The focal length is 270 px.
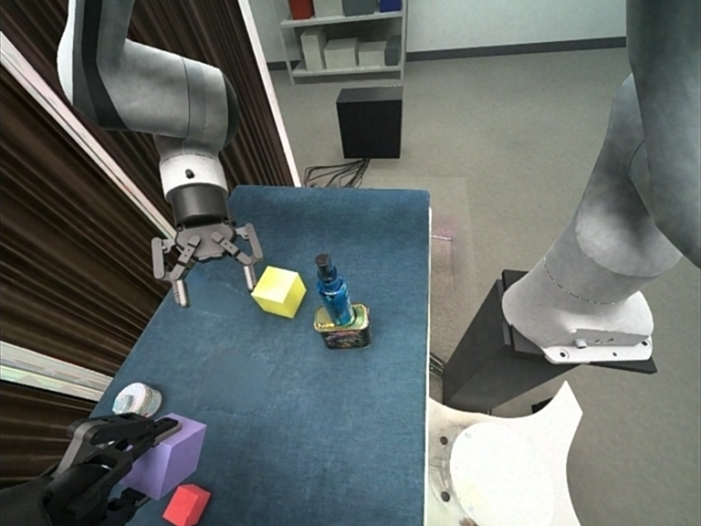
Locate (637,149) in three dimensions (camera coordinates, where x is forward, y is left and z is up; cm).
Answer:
(25.6, -27.0, 10.7)

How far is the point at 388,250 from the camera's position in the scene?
2.105 feet

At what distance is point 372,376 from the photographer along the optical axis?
0.481 m

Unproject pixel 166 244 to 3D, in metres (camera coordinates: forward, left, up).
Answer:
(0.392, 0.264, 0.027)

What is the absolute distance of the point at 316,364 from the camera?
1.656ft

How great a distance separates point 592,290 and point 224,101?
53.7 centimetres

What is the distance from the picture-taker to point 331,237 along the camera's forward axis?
0.685 m

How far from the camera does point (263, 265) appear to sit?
65.8cm

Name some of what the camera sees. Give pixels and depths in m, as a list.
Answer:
- pinkish-red cube [180, 510]: 0.375 m
- yellow cube [287, 287]: 0.529 m
- blue bottle [341, 308]: 0.400 m

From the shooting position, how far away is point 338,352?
514 mm

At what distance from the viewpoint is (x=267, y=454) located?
0.431 m

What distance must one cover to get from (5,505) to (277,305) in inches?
14.71

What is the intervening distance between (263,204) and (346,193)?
244 millimetres

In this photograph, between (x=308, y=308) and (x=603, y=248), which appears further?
(x=308, y=308)

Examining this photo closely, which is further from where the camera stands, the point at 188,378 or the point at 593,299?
the point at 188,378

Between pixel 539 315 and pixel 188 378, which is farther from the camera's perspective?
pixel 188 378

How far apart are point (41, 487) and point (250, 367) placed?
0.333 metres

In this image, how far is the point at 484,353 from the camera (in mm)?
605
